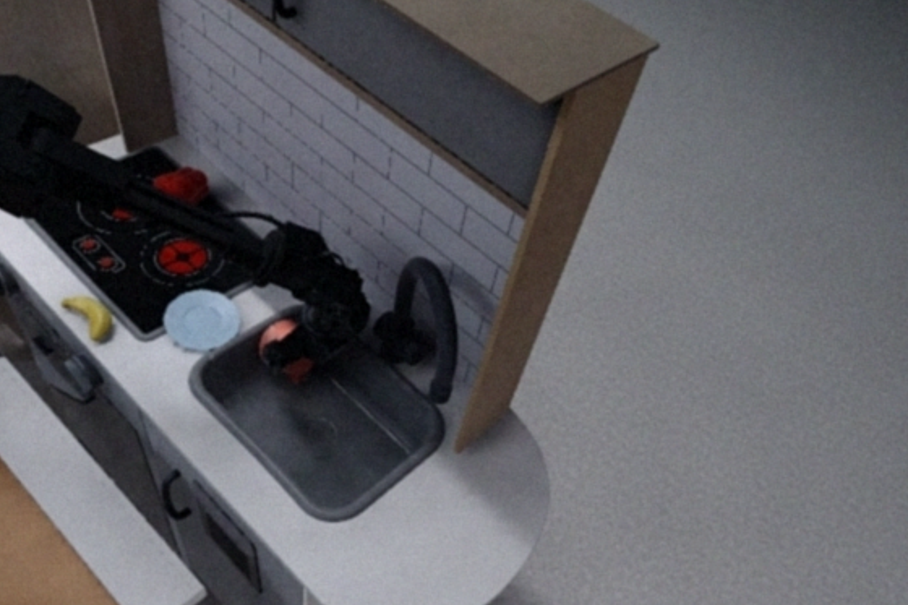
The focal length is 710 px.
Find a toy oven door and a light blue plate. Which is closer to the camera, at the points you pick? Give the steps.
Toy oven door: at (104, 445), depth ≈ 99.9 cm
Light blue plate: at (205, 315), depth ≈ 78.1 cm
Comparison: 78.1 < 99.9
Closer to the camera: light blue plate
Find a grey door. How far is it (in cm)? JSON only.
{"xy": [281, 597], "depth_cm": 72.5}
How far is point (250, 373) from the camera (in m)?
0.803
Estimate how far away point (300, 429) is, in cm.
79.4
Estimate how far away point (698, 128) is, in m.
2.292
